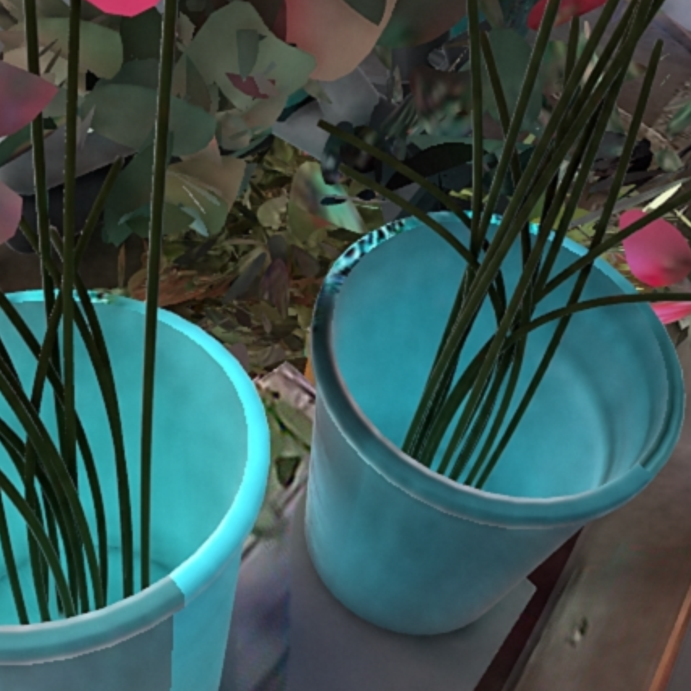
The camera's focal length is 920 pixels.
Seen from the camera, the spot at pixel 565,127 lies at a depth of 45.2 cm.
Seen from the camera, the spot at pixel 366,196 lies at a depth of 49.6 cm.
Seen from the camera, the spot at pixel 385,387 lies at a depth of 62.8 cm.
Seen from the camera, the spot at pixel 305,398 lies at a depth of 71.1 cm.
